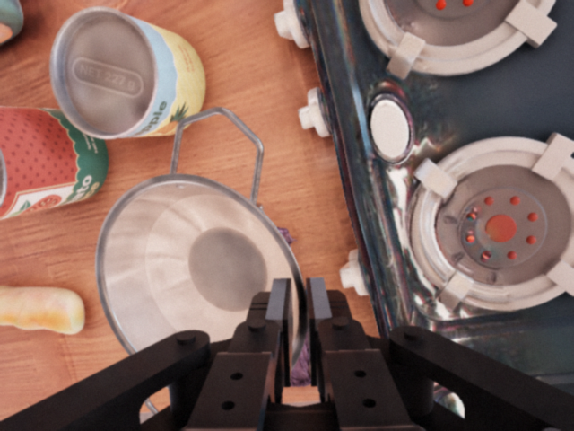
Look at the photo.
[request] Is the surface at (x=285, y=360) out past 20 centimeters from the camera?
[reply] no
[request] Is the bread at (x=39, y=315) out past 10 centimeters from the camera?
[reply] yes
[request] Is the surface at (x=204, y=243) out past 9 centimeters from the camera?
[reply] yes
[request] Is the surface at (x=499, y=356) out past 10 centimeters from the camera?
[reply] yes
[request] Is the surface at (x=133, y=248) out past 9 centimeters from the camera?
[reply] yes
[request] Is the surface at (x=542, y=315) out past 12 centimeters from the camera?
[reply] yes
